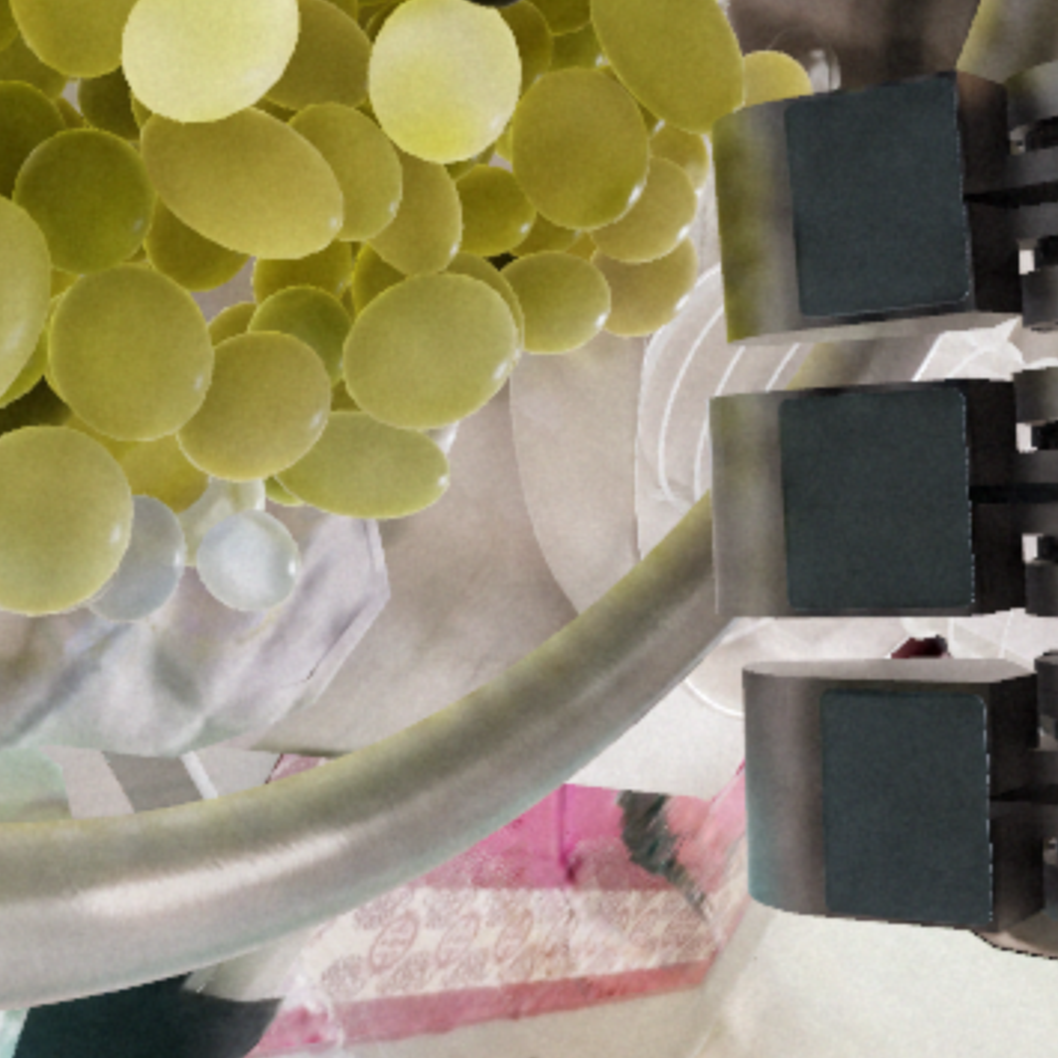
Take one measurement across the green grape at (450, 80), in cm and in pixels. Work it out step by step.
Real span ≈ 1.9 cm
Edge pixels: (372, 49), (515, 107)
Span in pixels = √((515 − 372)² + (107 − 49)²) = 154 px
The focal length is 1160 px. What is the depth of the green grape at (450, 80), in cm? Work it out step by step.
Distance from the camera = focal length × real span / span in pixels = 1160 × 1.9 / 154 = 14.3 cm
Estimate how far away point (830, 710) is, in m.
0.116
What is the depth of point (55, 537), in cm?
11.5
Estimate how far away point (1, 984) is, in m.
0.103
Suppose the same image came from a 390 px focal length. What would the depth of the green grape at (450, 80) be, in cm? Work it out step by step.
Distance from the camera = focal length × real span / span in pixels = 390 × 1.9 / 154 = 4.8 cm
